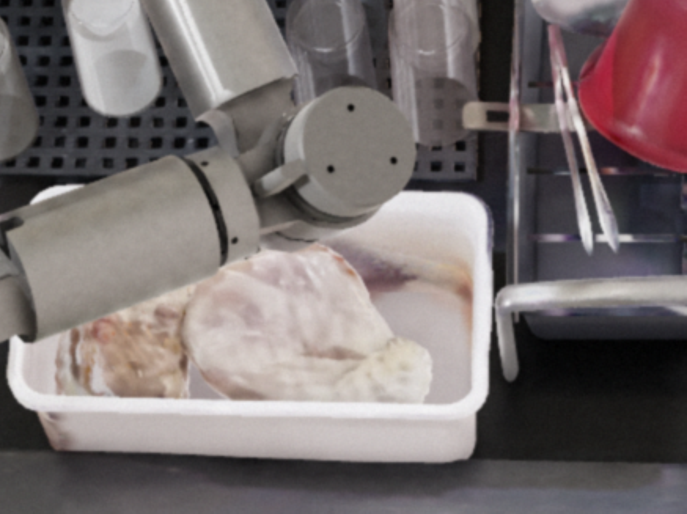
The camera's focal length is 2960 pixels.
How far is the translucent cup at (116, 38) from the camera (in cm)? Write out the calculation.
Real size ≈ 5.9 cm
Edge pixels: (72, 50), (150, 30)
Size in pixels = √((150 - 72)² + (50 - 30)²) = 81 px
Distance from the camera = focal length · real size / size in pixels = 2960 · 5.9 / 81 = 215.6 cm
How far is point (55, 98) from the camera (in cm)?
226.6
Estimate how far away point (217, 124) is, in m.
1.874
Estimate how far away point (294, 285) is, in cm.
206.1
